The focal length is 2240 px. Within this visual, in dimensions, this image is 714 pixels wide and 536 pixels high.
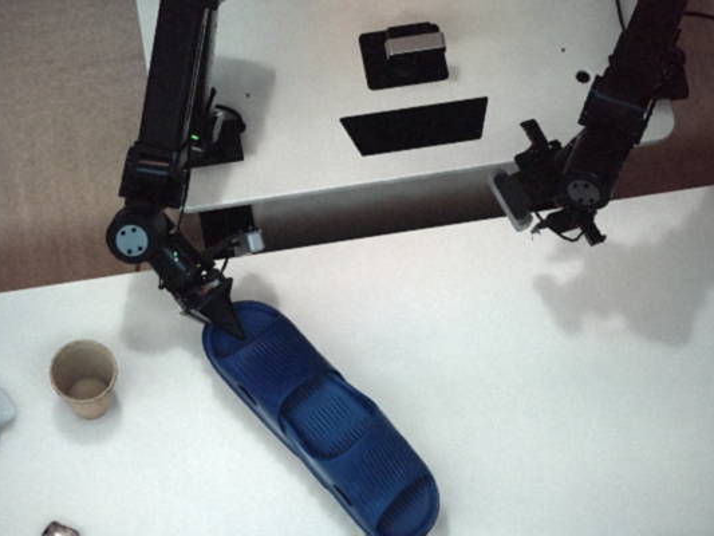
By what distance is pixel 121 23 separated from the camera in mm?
3885

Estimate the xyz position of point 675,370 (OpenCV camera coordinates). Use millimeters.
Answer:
(404, 130, 2843)

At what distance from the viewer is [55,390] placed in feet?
8.875

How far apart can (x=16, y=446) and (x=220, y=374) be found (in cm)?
27.7

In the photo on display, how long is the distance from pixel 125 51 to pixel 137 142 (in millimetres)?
1235

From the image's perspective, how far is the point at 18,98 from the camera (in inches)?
150.42

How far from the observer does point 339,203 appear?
338.4cm

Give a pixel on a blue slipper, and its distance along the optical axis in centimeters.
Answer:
(280, 351), 269.4 centimeters

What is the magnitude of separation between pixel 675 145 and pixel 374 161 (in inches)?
39.83

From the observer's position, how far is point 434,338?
285.3cm

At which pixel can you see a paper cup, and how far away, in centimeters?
[87,370], 279.1 centimeters

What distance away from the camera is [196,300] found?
8.950 feet

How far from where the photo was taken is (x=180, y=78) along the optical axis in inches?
103.06

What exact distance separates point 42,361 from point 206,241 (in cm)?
77.8

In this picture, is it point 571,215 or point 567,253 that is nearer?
point 571,215

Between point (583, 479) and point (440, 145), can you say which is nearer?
point (583, 479)

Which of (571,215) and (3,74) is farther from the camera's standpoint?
(3,74)

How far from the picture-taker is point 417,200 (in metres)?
3.427

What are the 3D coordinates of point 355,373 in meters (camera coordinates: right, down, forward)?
(-0.002, 0.133, 2.831)
